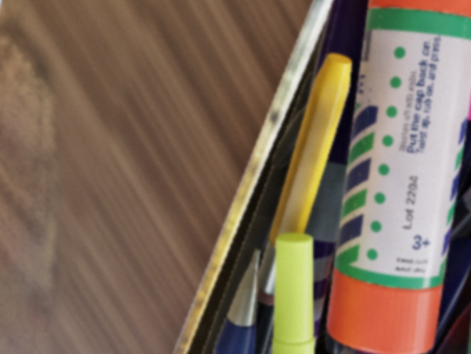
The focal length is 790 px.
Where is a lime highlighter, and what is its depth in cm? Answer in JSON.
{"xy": [298, 346], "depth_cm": 17.8}
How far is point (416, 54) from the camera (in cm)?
17.1
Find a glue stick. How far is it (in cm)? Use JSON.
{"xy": [398, 149], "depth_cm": 17.4}
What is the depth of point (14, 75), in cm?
24.9
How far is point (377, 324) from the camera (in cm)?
18.0
